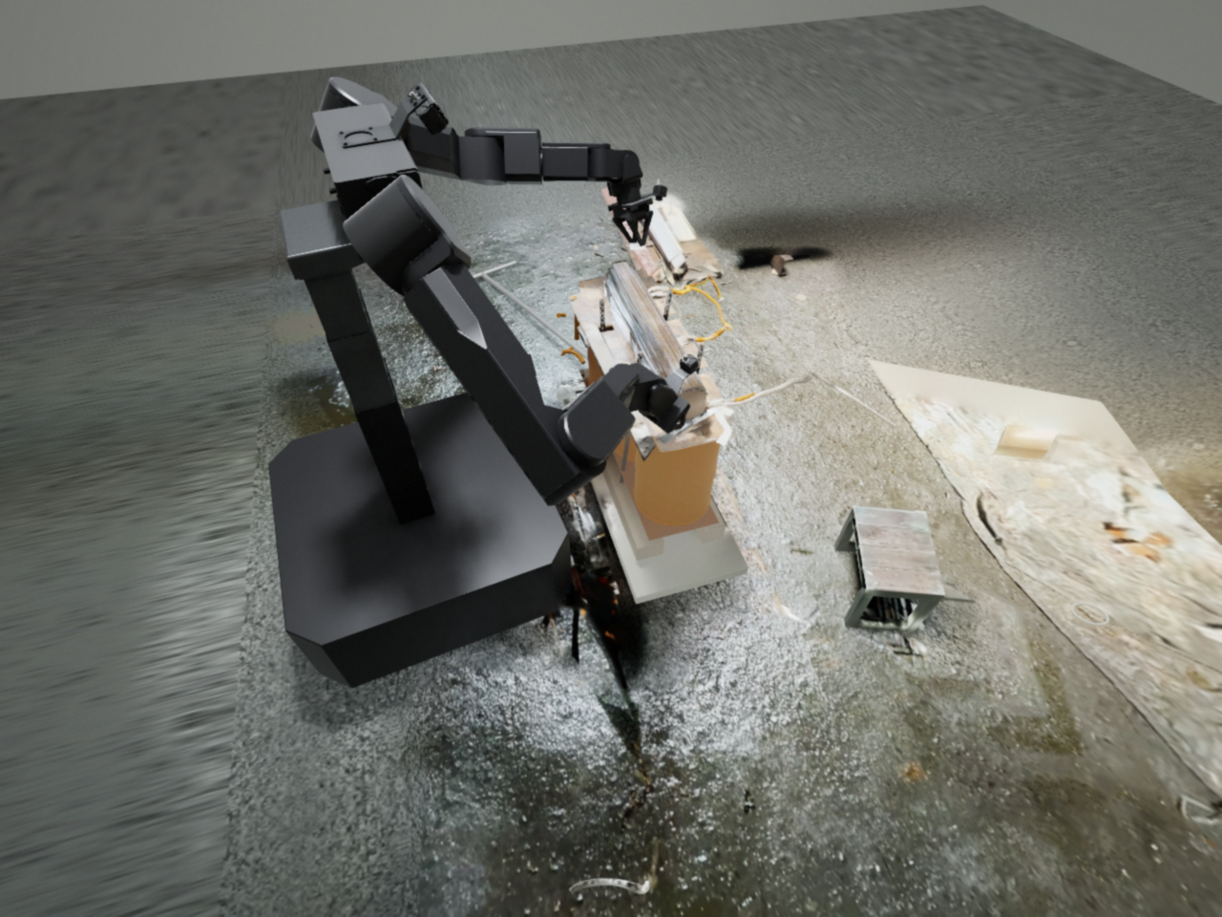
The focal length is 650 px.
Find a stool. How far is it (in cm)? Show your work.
Location: (891, 562)
Edges: (882, 508), (897, 631)
Apparent size = sqrt((897 - 882)^2 + (631 - 508)^2) = 124 px
Real size: about 29.4 cm
Depth = focal length * real size / apparent size = 650 * 29.4 / 124 = 154.1 cm
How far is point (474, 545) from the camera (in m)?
1.430
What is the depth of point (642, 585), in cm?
154.9
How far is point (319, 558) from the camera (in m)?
1.408
